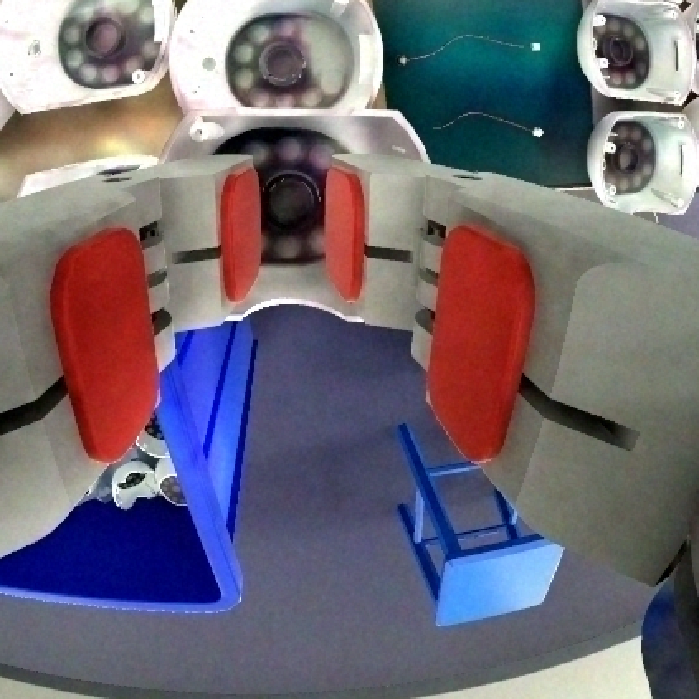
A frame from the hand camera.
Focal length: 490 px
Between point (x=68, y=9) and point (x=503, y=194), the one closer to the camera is point (x=503, y=194).
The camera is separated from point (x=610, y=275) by 44 mm.
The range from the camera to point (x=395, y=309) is 108 mm.
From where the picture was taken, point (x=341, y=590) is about 1700 mm away.
